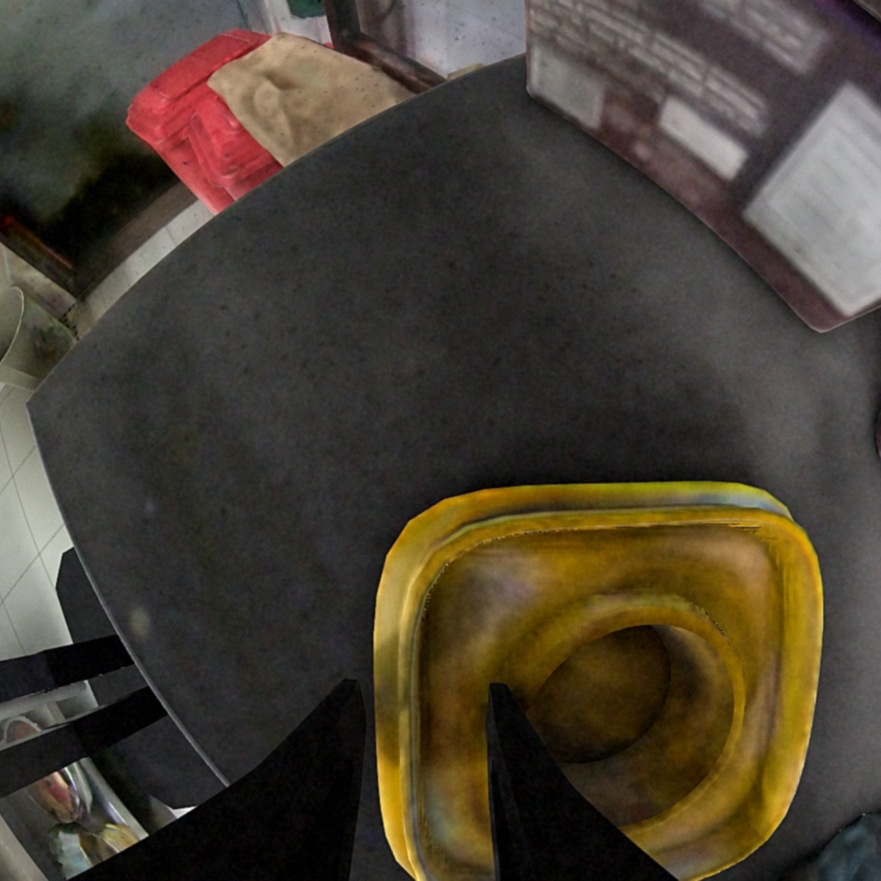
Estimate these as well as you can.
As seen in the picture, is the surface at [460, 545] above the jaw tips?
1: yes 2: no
1
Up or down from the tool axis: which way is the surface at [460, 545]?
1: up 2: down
1
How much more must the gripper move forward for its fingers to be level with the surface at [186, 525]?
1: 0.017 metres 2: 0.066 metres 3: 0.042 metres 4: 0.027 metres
3
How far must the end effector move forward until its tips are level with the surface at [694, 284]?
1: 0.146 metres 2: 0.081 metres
2
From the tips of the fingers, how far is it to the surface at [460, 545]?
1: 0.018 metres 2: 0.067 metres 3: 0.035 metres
3
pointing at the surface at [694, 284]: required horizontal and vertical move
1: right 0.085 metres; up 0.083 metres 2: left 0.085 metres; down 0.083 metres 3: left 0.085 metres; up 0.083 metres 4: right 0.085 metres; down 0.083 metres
1
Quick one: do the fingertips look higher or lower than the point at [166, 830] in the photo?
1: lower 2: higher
2
